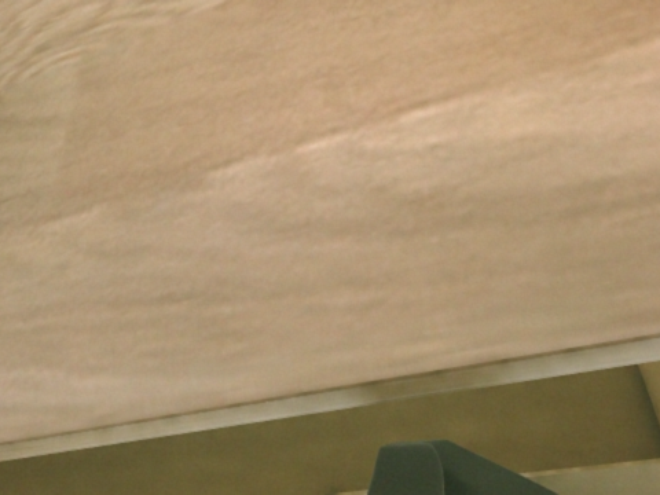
farther item, the spot at (x=220, y=458) vs the spot at (x=484, y=448): The spot at (x=220, y=458)
the spot at (x=209, y=455) vs the spot at (x=470, y=437) farther: The spot at (x=209, y=455)
the spot at (x=602, y=389) compared to the spot at (x=571, y=487), nearer: The spot at (x=571, y=487)
the spot at (x=612, y=461) depth value: 0.22 m
Distance (the spot at (x=602, y=389), the spot at (x=220, y=458)): 0.20 m
est. distance the spot at (x=209, y=455) to the spot at (x=612, y=461): 0.20 m
dist the spot at (x=571, y=487) to the spot at (x=470, y=437): 0.10 m
